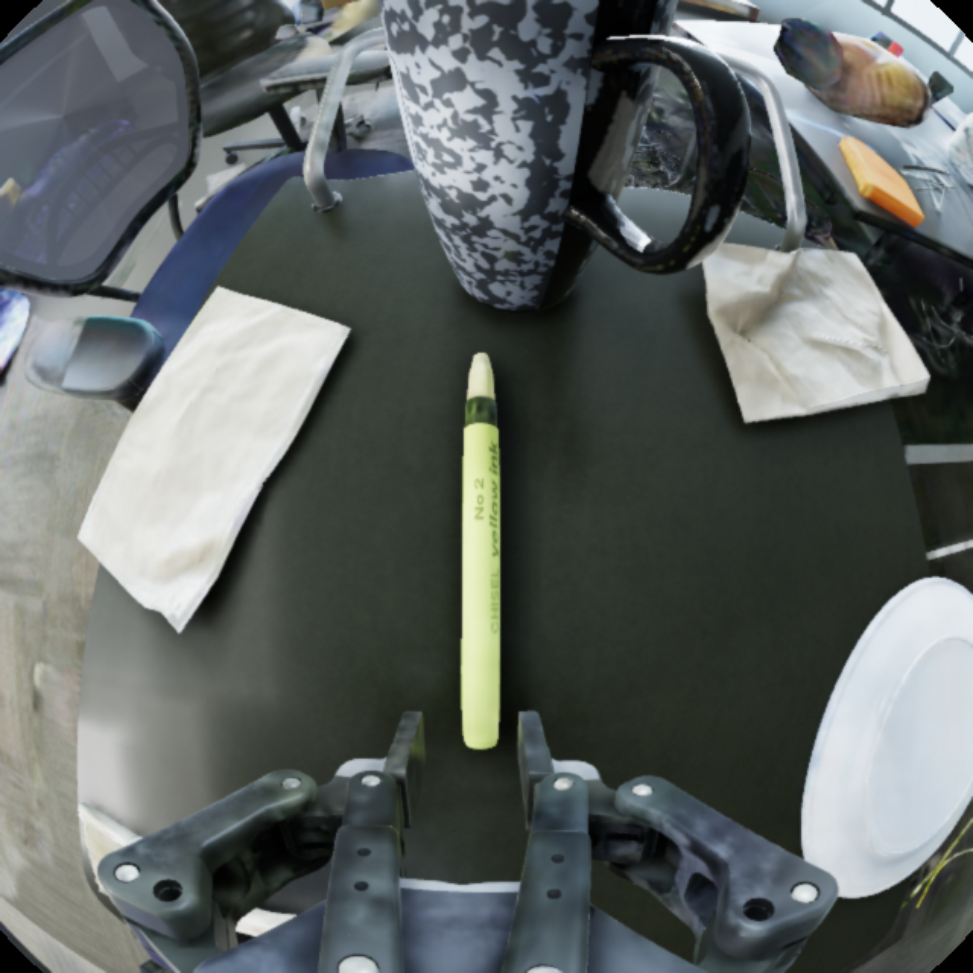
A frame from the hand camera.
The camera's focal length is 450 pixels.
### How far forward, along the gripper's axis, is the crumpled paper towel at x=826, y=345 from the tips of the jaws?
approx. 5.1 centimetres

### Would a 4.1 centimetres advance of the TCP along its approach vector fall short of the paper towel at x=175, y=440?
yes

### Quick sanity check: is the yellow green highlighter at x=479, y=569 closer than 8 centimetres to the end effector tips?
yes

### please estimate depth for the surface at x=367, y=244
approx. 22.0 centimetres

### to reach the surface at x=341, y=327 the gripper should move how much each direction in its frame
left: 6.4 centimetres / up: 15.9 centimetres / forward: 6.3 centimetres

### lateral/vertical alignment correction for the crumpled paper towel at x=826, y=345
right: 18.7 centimetres / up: 15.9 centimetres

